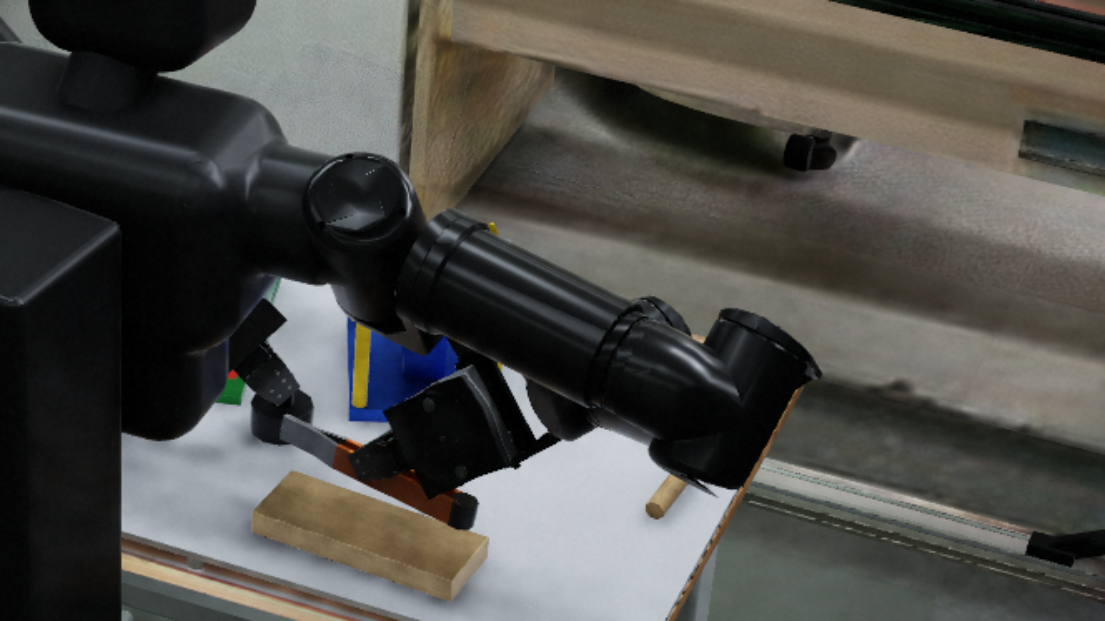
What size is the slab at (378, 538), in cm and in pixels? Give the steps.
Real size ≈ 20.3 cm
Edge pixels: (264, 499), (475, 571)
Size in the image = √((475 - 264)² + (571 - 499)²) = 223 px
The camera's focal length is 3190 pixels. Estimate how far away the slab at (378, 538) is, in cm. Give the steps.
Depth = focal length × real size / size in the image = 3190 × 20.3 / 223 = 290.4 cm
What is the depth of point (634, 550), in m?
2.866
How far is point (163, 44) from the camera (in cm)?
239.0
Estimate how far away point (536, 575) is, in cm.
282.9
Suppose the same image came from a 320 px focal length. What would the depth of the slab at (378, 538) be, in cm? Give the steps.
Depth = focal length × real size / size in the image = 320 × 20.3 / 223 = 29.1 cm
